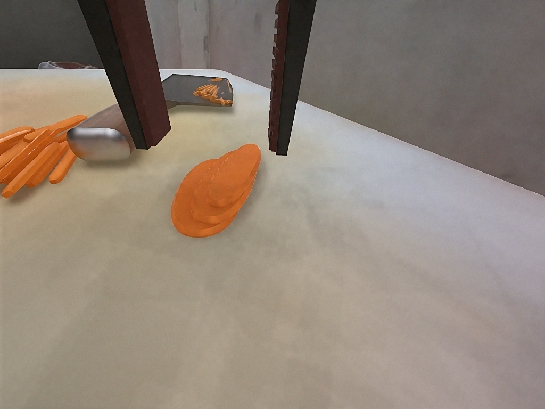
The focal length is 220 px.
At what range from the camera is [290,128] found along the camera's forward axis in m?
0.088

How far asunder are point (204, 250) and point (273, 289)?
30 mm

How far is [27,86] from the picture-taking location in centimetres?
25.0

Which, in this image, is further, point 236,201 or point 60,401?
point 236,201

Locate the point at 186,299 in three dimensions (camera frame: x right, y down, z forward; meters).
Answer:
(-0.026, 0.029, 0.069)

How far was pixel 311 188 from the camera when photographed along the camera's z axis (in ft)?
0.409

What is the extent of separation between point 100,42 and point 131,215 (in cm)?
6.2

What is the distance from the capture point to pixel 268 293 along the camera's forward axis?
0.072 metres

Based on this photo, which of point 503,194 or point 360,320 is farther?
point 503,194

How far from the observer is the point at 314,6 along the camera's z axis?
0.066m

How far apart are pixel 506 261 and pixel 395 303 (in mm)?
60

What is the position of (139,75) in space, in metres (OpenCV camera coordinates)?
(-0.046, -0.045, 0.078)

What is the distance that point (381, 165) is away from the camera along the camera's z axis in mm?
154

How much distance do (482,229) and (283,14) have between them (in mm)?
126

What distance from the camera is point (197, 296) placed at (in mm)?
70

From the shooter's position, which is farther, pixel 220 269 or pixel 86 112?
pixel 86 112

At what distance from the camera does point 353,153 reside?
16.8 centimetres
